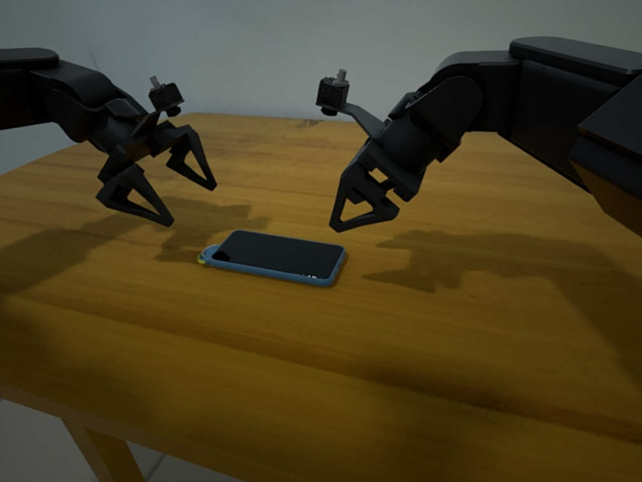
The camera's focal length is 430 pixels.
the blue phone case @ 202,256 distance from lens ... 22 inches
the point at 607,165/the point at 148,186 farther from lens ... the point at 148,186
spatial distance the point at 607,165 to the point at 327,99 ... 10 inches
